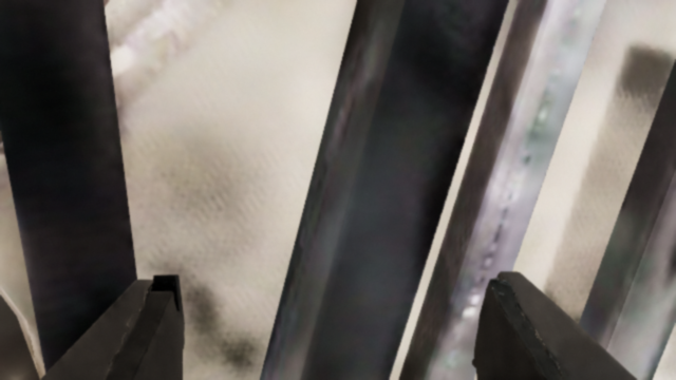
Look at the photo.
The spot at pixel <75, 1> lies roughly 80 mm from the fingertips.
The spot at pixel <507, 242> lies roughly 118 mm from the fingertips.
The spot at pixel <128, 122> lies roughly 94 mm from the fingertips.
